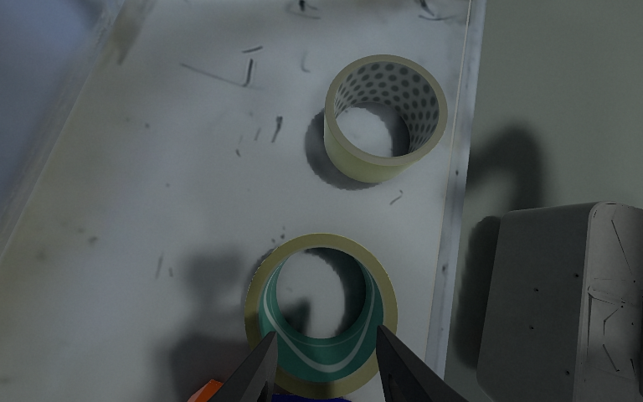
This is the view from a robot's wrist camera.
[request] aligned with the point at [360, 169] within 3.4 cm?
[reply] No.
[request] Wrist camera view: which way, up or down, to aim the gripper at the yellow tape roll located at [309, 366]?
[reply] Down.
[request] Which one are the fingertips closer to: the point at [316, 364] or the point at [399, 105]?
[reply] The point at [316, 364].
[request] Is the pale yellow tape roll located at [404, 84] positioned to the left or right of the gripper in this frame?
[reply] Right.
